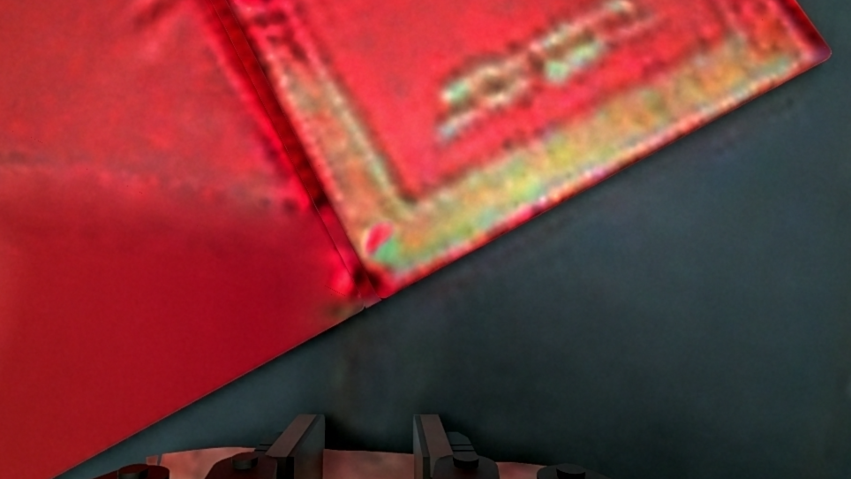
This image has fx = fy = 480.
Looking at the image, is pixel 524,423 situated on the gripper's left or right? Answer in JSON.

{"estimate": "right"}

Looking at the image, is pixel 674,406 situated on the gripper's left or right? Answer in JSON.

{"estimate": "right"}

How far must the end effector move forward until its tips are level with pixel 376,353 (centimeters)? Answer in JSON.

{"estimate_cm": 0.9}

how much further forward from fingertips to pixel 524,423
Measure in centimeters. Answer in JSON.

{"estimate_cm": 0.9}

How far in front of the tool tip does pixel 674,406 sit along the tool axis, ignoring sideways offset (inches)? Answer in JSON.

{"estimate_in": 0.3}

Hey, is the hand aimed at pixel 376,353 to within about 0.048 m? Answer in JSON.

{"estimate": true}

